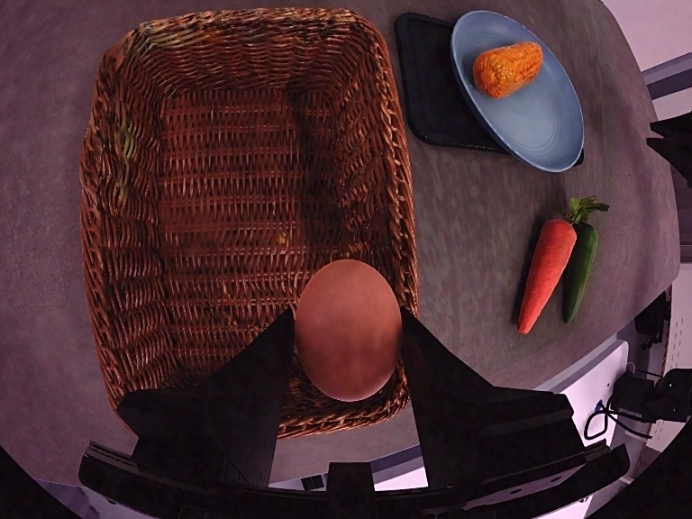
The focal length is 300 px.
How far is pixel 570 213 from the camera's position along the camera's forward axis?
27.0 centimetres

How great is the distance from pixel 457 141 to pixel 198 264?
242mm

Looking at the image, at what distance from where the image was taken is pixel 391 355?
0.11m

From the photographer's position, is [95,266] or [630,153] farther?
[630,153]

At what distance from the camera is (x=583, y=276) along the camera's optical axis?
0.28 m

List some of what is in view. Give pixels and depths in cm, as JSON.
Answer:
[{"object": "carrot", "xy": [540, 286], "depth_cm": 25.7}, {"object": "corn cob", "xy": [495, 73], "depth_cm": 21.5}, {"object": "egg", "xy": [368, 334], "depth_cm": 10.3}, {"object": "green vegetable", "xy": [587, 254], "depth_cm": 27.8}, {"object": "brown wicker basket", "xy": [264, 191], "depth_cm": 21.2}]

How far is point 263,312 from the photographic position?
0.21 meters

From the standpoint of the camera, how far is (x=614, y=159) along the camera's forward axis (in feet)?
1.12

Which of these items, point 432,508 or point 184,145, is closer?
point 432,508

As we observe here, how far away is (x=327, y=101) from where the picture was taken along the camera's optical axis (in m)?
0.22

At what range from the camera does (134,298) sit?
16.3 cm

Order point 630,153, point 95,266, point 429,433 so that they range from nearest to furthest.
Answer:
1. point 429,433
2. point 95,266
3. point 630,153

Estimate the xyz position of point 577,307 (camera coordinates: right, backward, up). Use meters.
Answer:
(0.272, -0.283, -0.057)

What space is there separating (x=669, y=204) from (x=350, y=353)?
2.793ft

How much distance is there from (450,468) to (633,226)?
563 mm

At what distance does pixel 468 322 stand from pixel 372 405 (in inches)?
5.25

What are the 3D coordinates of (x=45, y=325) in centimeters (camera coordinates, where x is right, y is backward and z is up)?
(-27.1, -17.4, -6.0)

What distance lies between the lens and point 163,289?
19.2cm
